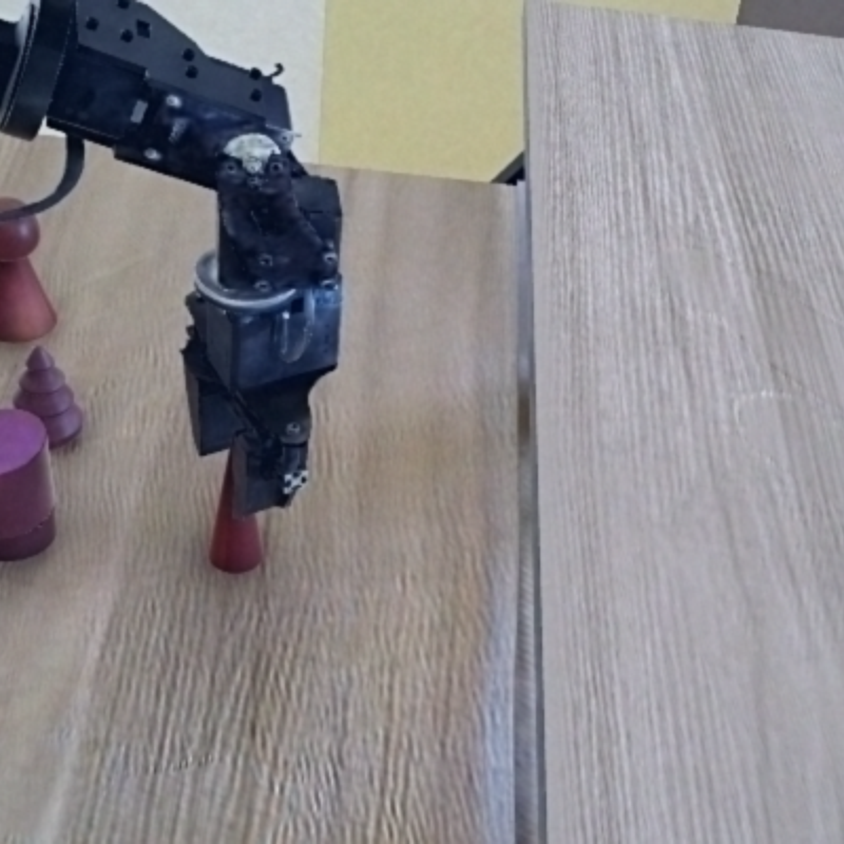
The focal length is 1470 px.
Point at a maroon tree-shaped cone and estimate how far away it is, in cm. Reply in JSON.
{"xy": [36, 382], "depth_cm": 67.6}
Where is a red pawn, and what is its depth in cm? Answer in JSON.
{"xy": [13, 294], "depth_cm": 73.9}
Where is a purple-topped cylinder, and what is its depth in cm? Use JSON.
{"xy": [3, 463], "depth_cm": 60.9}
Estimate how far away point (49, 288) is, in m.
0.788
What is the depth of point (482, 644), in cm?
64.4
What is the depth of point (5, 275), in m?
0.735
